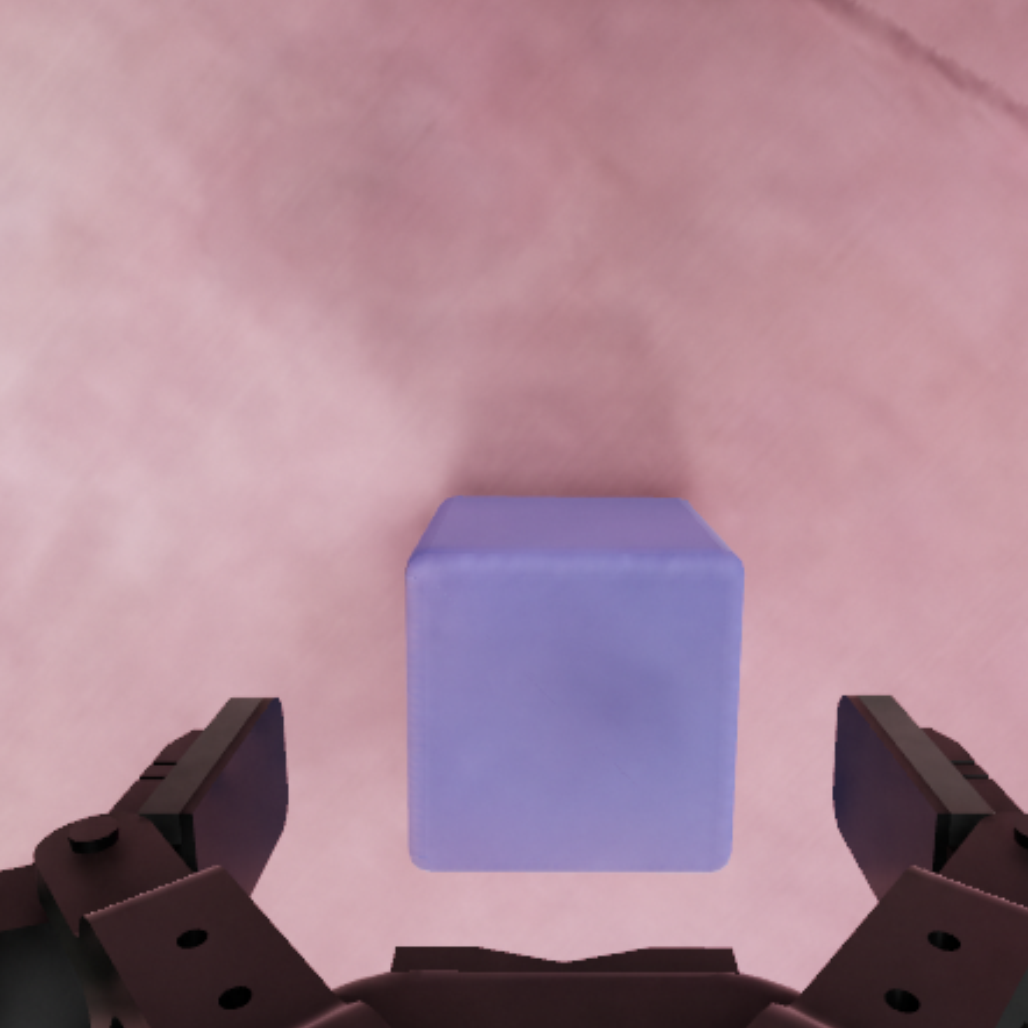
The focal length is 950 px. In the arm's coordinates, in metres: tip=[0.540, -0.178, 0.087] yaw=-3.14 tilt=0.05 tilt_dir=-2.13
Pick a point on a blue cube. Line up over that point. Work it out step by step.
Blue cube: pixel (636, 670)
Spot straight below the gripper: (550, 656)
Gap right in the image ≈ 0.017 m
Gap up in the image ≈ -0.003 m
Image right, in the arm's axes = (cos(yaw), sin(yaw)) = (cos(-3.14), sin(-3.14)) = (-1.000, -0.002)
Image up, in the arm's axes = (-sin(yaw), cos(yaw)) = (0.002, -1.000)
Move = gap right · image right + gap up · image up = 0.017 · (-1.000, -0.002) + (-0.003) · (0.002, -1.000) = (-0.017, 0.003) m
Goal = tip + move = (0.540, -0.178) + (-0.017, 0.003) = (0.523, -0.175) m
Length of the move = √((-0.017)² + 0.003²) = 0.017 m
Already lined up (within 0.02 m)? 0.017 < 0.02, so yes
